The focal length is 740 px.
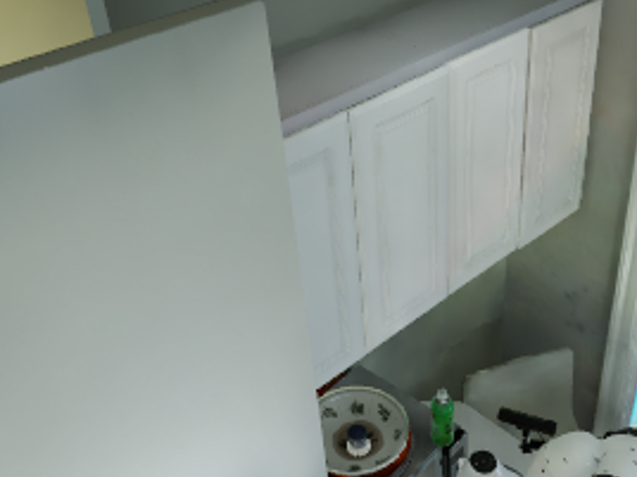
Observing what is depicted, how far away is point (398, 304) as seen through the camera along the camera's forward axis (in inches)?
81.67

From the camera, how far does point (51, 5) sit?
155.9 cm

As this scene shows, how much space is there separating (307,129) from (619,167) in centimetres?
131.6

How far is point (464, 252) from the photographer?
221.5cm

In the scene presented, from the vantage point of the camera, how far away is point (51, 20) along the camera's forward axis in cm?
157.1

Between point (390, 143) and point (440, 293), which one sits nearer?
point (390, 143)

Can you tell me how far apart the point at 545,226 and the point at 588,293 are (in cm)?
48.2

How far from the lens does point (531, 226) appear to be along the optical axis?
2.393 meters

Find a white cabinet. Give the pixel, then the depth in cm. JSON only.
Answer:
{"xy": [393, 150], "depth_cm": 179.8}

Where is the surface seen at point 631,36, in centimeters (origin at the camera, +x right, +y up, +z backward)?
(94.7, 61.2, -218.7)

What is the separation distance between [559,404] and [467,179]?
1351mm

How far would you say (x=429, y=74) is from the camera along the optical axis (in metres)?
1.786

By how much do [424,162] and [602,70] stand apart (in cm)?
82.8

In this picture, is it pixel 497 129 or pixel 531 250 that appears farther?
pixel 531 250

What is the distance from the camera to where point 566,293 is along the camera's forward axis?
286.7 centimetres

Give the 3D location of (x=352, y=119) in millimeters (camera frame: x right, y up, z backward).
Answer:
(80, 272, -1666)

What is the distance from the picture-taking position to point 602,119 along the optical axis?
2.394 metres
